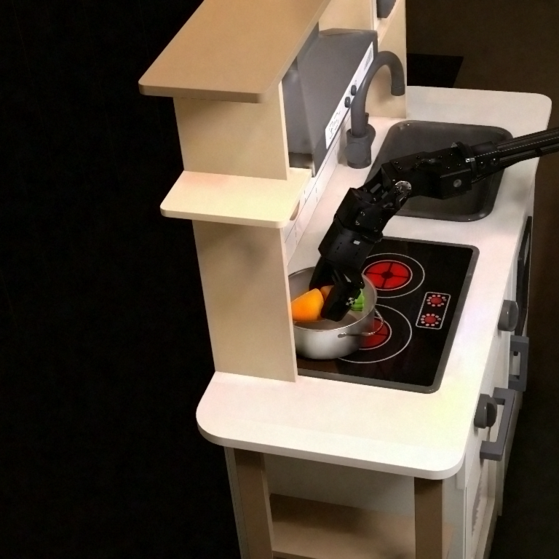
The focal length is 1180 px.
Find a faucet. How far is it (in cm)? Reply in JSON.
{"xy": [360, 148], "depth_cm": 162.4}
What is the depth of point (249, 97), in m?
1.01
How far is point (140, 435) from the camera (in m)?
2.05
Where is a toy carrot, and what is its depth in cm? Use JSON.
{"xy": [311, 299], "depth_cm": 131.3}
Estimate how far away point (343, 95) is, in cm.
123.1
